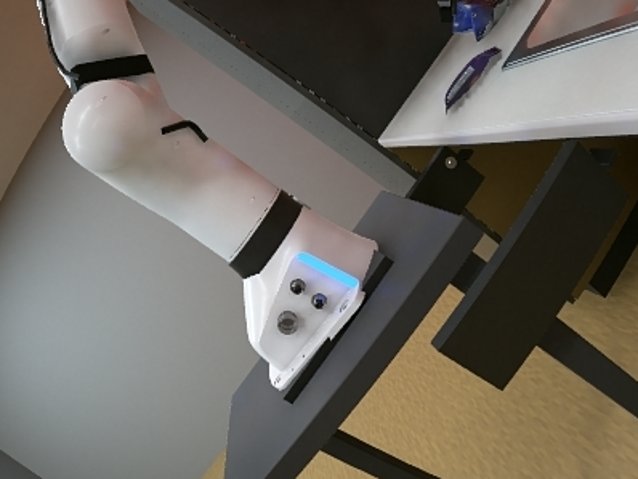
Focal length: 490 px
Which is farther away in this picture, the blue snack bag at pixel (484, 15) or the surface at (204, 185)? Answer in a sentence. When the blue snack bag at pixel (484, 15) and the surface at (204, 185) are compared by camera distance, the farther is the blue snack bag at pixel (484, 15).
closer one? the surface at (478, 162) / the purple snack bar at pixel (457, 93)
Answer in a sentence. Checking the surface at (478, 162) against the purple snack bar at pixel (457, 93), the one with less depth is the purple snack bar at pixel (457, 93).
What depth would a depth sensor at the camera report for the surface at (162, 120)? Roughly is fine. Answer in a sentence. The range from the camera to the surface at (162, 120) is 49 cm.
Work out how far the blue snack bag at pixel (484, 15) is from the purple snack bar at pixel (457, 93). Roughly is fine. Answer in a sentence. The purple snack bar at pixel (457, 93) lies at a distance from the blue snack bag at pixel (484, 15) of about 23 cm.
